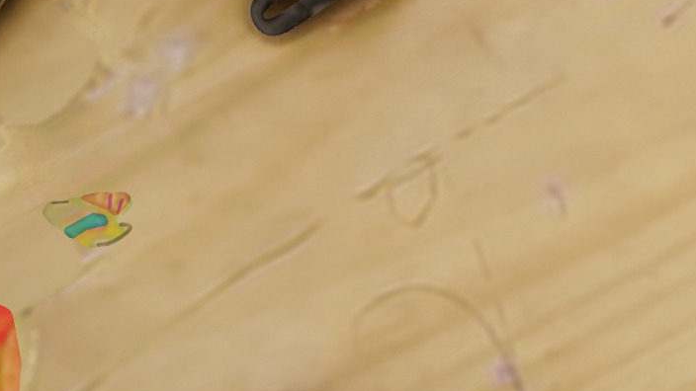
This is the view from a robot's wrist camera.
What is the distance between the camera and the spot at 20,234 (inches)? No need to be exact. About 10 in
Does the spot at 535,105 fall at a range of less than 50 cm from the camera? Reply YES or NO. YES
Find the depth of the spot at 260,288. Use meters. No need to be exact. About 0.25 m
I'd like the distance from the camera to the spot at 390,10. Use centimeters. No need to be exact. About 28 cm
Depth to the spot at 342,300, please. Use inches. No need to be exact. About 10 in
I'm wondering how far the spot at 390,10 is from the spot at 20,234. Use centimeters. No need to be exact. About 12 cm
